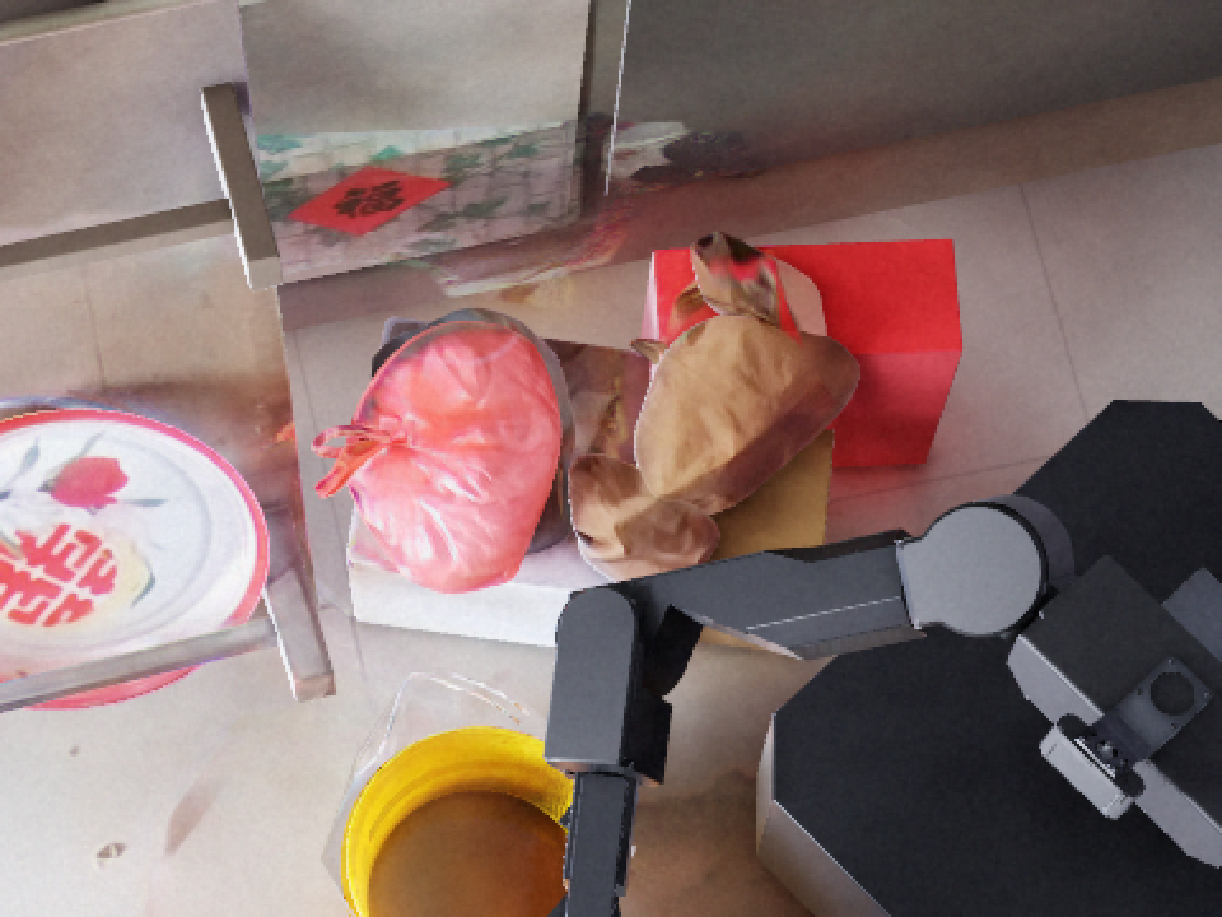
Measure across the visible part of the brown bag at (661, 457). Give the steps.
Physical size ≈ 29.1 cm
Opposite edges: (580, 547), (778, 329)
Size in pixels = √((778 − 580)² + (547 − 329)²) = 294 px
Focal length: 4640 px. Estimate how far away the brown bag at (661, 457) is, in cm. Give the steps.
Depth = focal length × physical size / size in pixels = 4640 × 29.1 / 294 = 459.3 cm
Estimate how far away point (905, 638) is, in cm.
419.0
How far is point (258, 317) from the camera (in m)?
4.430
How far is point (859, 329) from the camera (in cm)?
458.8
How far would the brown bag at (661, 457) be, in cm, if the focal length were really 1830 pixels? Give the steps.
Depth = focal length × physical size / size in pixels = 1830 × 29.1 / 294 = 181.1 cm
